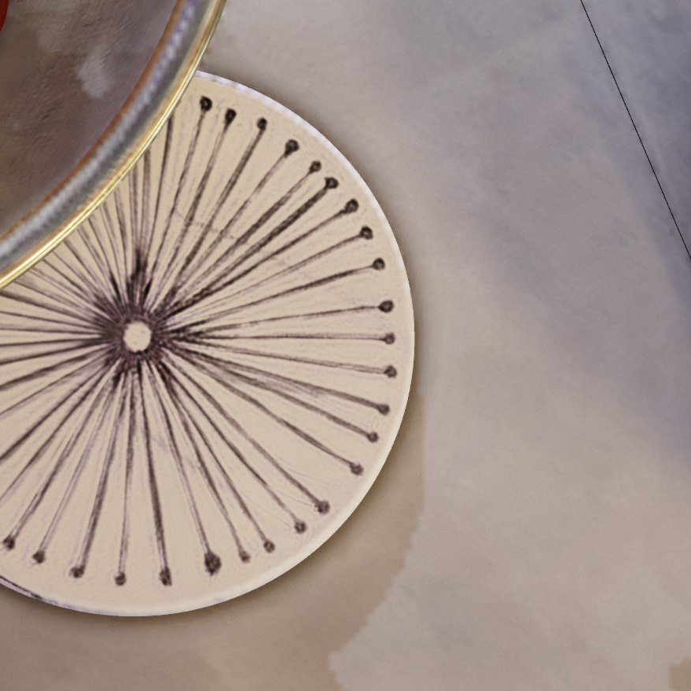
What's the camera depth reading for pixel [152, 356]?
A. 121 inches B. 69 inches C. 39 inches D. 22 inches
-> D
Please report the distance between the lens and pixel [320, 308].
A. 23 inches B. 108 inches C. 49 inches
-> A
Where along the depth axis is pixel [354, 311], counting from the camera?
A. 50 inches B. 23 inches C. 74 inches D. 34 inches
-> B
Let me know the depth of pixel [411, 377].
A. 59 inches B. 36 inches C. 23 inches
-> C
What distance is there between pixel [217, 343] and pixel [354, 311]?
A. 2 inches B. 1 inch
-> B
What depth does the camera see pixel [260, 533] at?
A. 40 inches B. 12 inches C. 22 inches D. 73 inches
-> C
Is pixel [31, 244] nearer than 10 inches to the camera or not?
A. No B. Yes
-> A
